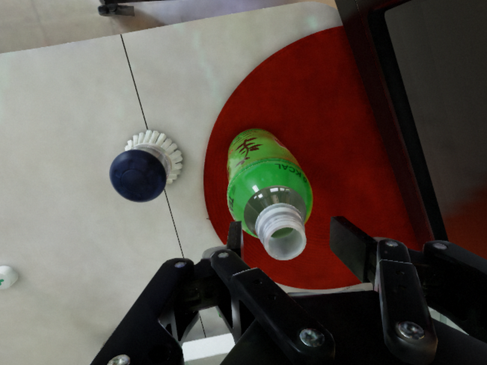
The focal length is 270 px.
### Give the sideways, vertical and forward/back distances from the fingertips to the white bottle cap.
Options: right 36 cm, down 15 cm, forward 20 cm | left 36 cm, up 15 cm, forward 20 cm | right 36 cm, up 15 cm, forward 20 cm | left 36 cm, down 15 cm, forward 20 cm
left 36 cm, down 15 cm, forward 20 cm

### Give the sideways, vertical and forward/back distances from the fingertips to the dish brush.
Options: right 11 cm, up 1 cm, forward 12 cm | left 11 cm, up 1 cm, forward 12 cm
left 11 cm, up 1 cm, forward 12 cm

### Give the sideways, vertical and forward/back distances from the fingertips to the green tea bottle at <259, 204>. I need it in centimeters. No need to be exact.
Left 1 cm, up 1 cm, forward 2 cm

